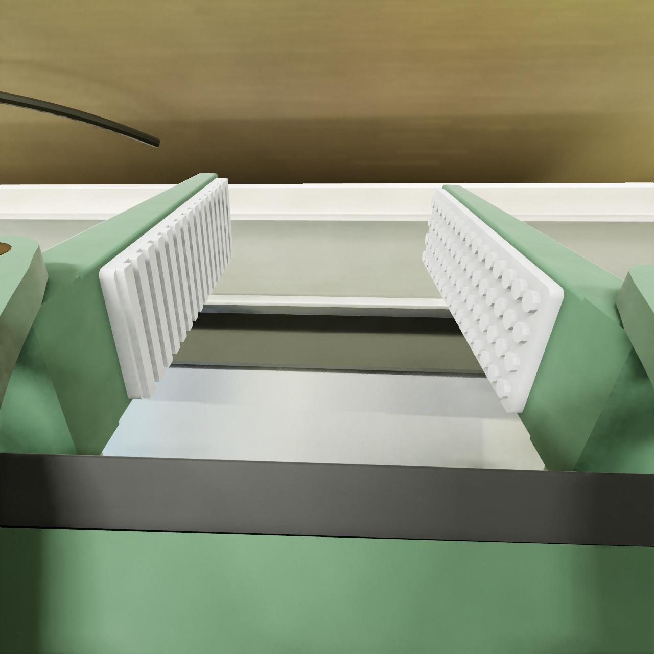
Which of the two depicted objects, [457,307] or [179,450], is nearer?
[457,307]

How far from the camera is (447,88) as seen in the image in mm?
211

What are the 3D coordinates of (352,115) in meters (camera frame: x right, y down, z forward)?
(0.014, -0.119, 0.233)

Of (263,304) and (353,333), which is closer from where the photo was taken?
(263,304)

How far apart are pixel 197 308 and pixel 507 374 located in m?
0.063

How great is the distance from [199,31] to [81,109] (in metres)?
0.098

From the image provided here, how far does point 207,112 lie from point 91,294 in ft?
0.722

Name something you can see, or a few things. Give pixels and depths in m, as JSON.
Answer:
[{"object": "black cable", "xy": [134, 135], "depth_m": 0.203}]

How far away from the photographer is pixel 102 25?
182mm

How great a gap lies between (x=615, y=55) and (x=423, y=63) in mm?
85

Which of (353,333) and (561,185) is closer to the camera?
(561,185)

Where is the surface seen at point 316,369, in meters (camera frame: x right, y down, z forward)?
(-0.009, 0.035, 0.349)

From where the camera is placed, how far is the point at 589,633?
19 millimetres

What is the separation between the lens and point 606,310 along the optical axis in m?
0.048

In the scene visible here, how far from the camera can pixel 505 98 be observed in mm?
216

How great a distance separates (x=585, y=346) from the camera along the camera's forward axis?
50 millimetres

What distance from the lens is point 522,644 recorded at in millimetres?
18

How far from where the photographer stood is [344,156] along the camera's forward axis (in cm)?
27.2
